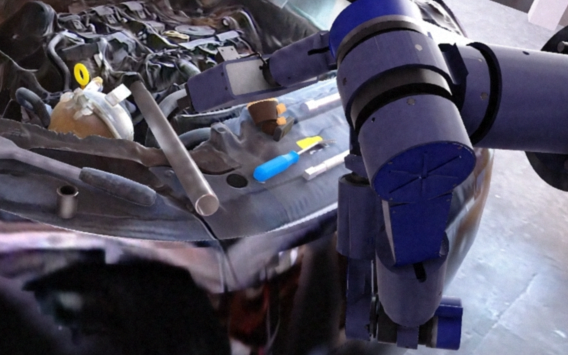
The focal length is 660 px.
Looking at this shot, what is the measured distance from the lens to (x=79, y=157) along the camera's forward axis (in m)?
0.975

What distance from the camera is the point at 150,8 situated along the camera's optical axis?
1587mm

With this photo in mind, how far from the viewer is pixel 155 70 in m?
1.363

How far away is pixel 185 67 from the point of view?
1389 mm

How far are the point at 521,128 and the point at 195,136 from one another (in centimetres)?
75.5

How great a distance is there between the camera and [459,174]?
521mm

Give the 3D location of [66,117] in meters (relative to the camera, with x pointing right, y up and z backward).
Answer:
(-0.357, 0.098, -1.108)

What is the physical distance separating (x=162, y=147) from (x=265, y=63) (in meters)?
0.310

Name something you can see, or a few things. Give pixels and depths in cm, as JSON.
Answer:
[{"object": "metal socket", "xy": [66, 195], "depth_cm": 86.1}, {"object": "long silver pipe", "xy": [182, 169], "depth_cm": 96.3}, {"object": "dark grey hose", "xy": [43, 112], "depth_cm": 113.3}, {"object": "ratchet", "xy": [4, 145], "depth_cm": 92.7}, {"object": "thin hose", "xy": [56, 57], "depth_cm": 128.2}]

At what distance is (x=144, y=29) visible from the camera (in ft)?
4.820

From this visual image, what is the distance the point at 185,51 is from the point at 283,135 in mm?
412

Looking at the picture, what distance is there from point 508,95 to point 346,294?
0.363 meters

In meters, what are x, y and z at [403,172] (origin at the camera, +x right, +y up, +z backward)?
(0.091, 0.004, -0.503)

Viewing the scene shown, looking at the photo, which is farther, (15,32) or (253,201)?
(15,32)

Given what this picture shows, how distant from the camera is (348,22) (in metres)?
0.566

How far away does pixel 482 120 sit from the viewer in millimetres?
555

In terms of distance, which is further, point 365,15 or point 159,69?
point 159,69

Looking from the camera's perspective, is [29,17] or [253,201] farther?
[29,17]
